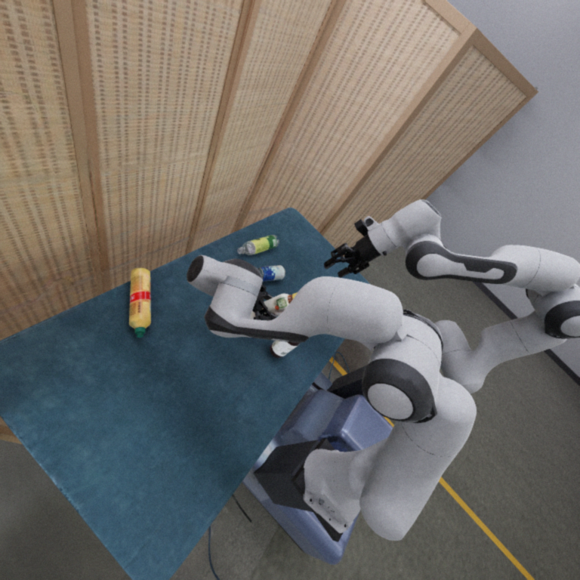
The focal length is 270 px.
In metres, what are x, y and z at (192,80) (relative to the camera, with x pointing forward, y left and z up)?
(0.845, 0.309, 0.663)

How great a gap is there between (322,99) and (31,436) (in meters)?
1.629

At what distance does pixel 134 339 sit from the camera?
0.826 metres

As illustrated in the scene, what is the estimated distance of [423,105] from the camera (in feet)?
3.784

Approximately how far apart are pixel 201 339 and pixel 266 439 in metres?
0.390

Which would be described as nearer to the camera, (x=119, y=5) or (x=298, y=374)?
(x=119, y=5)

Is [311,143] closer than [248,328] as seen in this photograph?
No

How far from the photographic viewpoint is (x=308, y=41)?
44.29 inches

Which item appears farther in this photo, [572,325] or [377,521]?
[572,325]

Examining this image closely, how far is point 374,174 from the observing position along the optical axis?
4.698 feet

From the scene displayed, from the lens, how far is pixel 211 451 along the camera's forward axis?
0.768 meters

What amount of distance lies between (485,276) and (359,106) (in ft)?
3.355

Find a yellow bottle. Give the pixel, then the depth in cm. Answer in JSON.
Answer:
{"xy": [141, 291], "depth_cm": 85.4}

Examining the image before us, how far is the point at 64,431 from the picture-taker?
0.652 meters

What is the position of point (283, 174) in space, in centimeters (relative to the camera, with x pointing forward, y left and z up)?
(162.9, 3.9, 70.7)

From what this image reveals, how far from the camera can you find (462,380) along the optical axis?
2.812ft

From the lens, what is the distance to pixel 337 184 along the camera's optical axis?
1515 millimetres

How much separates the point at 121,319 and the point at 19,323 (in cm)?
69.0
